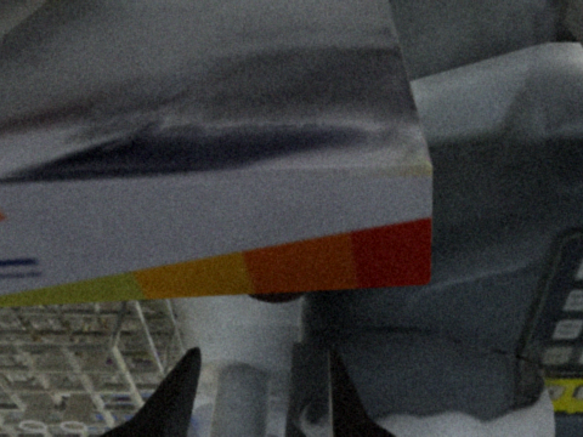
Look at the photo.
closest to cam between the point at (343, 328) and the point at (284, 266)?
The point at (284, 266)
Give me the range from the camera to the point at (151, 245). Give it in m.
0.115 m
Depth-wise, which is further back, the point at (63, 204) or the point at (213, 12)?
The point at (213, 12)
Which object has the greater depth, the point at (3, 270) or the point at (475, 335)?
The point at (475, 335)
